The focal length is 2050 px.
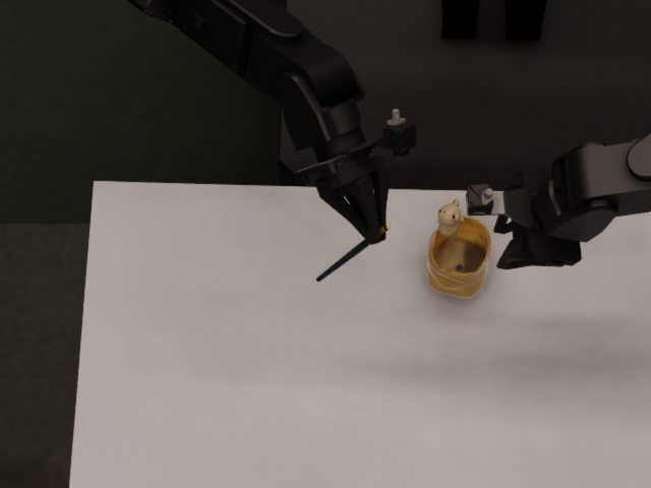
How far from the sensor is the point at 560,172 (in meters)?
2.14

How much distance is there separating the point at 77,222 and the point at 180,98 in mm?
263

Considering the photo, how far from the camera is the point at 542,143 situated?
2.94 metres

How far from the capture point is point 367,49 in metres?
3.00

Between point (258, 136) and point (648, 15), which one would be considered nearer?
point (648, 15)

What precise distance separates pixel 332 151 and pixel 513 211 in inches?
7.86

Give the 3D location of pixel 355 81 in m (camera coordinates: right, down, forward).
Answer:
(0.032, -0.170, 2.159)

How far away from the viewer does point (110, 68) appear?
10.760 feet

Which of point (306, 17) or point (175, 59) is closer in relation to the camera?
point (306, 17)

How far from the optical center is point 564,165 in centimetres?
214.1

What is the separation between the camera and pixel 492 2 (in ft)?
9.94

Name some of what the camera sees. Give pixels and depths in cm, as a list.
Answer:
- mustard yellow holder (459, 232): 239.9 cm
- makeup brush (358, 247): 219.1 cm

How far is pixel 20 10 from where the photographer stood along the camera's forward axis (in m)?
3.32

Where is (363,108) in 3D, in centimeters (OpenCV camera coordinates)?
(5.5, -19.6, 296.2)

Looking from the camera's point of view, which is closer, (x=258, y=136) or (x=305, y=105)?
(x=305, y=105)

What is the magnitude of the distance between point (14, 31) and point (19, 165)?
9.45 inches

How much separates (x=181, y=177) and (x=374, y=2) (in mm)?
426

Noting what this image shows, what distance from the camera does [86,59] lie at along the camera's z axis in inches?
129.40
